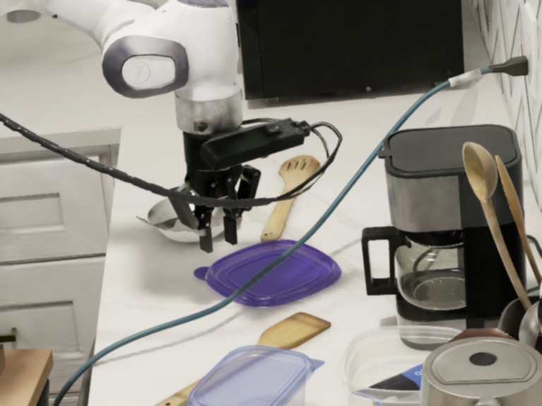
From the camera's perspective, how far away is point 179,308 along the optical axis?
2749 mm

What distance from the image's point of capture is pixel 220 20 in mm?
2570

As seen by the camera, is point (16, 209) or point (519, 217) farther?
point (16, 209)

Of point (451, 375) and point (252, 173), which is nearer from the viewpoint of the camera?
point (451, 375)

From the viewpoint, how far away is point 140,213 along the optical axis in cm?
303.6

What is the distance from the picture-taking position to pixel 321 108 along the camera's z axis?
335.0cm

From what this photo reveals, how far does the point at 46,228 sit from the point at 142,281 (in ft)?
2.098

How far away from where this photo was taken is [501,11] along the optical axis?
10.713ft

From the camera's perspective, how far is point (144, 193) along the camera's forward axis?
310.0 cm

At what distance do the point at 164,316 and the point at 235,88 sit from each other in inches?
13.34

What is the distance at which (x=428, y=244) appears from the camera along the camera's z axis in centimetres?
255.4

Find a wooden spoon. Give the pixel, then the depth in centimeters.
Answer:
(482, 177), 238.8 centimeters

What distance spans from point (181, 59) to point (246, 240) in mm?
434

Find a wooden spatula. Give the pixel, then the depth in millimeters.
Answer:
(274, 335), 2642 millimeters

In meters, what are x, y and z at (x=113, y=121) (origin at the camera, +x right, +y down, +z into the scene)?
(-0.264, -0.137, 3.372)

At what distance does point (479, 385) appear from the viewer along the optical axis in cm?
204.5

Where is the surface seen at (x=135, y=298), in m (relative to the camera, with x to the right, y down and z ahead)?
(-0.188, 0.133, 2.786)

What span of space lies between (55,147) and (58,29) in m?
1.287

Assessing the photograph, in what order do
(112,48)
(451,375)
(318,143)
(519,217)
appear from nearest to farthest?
1. (451,375)
2. (519,217)
3. (112,48)
4. (318,143)
